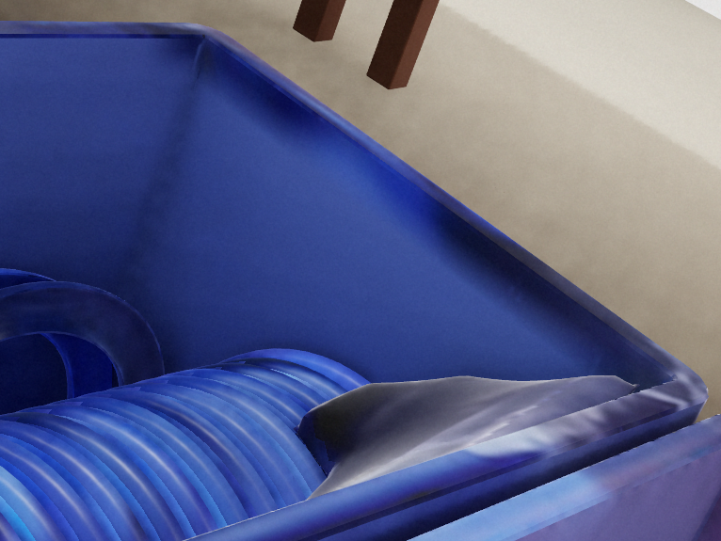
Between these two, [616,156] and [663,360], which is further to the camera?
[616,156]

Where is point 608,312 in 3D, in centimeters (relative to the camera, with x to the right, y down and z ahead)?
(15.0, 2.6, 91.8)

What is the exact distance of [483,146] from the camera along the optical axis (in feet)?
7.608

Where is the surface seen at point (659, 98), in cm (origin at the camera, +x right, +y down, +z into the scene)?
(55.6, -32.1, 282.9)

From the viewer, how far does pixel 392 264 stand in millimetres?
1001

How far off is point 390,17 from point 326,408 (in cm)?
149.4

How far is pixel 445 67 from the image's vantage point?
2571 millimetres

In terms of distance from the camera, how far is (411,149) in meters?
2.214

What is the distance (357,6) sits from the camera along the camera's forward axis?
2.691 m

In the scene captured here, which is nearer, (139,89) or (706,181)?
(139,89)

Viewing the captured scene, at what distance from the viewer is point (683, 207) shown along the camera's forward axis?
2.384m

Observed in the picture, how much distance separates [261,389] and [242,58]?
242mm

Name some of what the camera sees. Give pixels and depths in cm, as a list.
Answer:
- dark blue ring (133, 338): 110.0 cm

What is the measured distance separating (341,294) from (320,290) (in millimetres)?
19

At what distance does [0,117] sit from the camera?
39.16 inches

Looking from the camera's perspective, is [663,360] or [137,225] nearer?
[663,360]

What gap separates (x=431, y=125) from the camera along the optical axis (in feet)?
7.611

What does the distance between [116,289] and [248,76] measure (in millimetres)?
208
